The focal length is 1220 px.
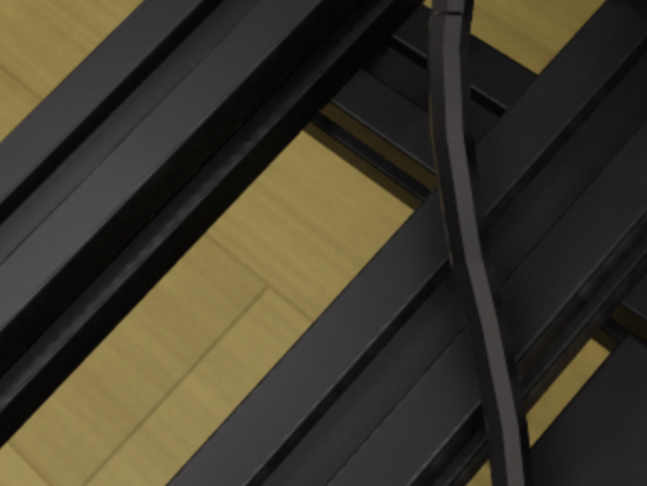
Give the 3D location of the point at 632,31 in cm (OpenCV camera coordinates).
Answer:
(5.3, -3.7, 21.2)

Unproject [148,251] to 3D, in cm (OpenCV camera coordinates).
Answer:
(-3.4, 0.2, 23.4)

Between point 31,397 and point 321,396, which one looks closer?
point 321,396

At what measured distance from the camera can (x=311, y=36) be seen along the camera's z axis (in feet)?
0.76

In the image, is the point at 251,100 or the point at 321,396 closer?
the point at 321,396

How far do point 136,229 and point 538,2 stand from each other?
3.159 ft

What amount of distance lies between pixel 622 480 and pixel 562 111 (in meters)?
0.06

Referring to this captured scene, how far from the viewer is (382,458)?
0.621ft

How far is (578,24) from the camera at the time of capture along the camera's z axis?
111.5 centimetres

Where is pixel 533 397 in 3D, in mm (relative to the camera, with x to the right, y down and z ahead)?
(36, 27, 214)

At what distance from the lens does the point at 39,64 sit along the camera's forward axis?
1.21m

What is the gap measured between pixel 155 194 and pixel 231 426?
0.05m

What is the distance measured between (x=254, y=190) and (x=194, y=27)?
34.30 inches

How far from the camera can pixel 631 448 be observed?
207 millimetres

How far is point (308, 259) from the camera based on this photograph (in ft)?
3.50

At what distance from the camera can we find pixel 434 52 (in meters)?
0.18

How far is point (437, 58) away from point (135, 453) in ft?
2.90

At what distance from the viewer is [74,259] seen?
21.5 cm

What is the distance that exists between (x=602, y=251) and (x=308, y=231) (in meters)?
0.88

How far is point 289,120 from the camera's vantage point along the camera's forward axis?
24.4 cm

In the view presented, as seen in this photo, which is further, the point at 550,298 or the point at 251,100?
the point at 251,100
